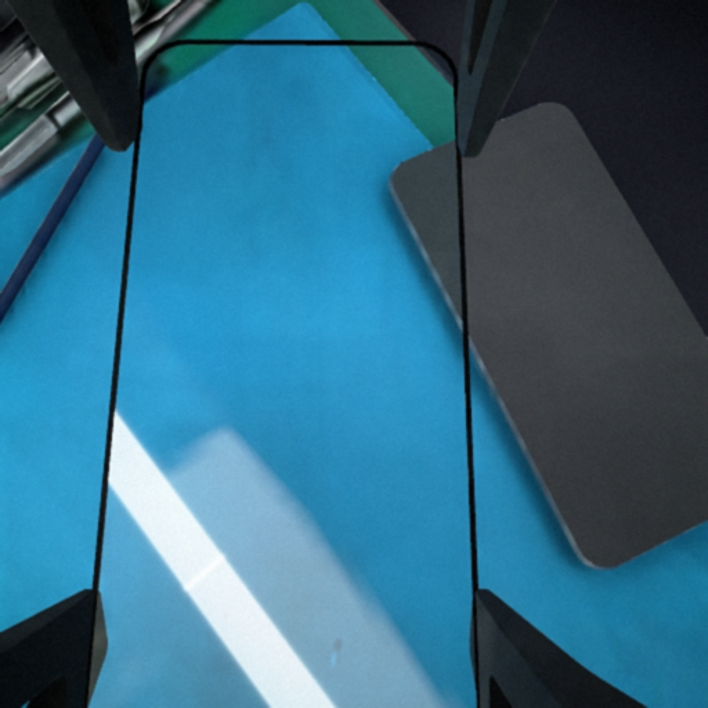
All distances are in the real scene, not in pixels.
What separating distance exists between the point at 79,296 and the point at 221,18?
123mm

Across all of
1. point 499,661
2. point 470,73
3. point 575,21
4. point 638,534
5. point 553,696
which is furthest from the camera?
point 575,21

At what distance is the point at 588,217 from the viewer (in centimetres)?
19.2

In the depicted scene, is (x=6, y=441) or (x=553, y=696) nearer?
(x=553, y=696)

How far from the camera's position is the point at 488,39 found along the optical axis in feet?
0.317

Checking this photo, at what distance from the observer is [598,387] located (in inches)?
7.09

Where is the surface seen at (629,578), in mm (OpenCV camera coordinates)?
(88, 71, 176)

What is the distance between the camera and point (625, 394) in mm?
180

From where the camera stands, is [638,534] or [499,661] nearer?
[499,661]

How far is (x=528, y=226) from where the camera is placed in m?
0.191

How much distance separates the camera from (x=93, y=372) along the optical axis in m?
0.188

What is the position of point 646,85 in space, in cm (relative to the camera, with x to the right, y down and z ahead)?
(58.2, -53.5, 110.6)

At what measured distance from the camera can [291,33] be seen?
21.4 cm

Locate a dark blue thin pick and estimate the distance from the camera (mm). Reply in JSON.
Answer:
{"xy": [20, 277], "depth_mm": 190}

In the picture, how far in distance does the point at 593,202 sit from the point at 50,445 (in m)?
0.201

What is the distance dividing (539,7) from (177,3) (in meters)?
0.180

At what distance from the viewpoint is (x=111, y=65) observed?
111 millimetres

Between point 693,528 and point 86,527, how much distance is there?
0.192m

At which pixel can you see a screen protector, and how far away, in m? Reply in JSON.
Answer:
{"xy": [357, 487], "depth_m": 0.106}
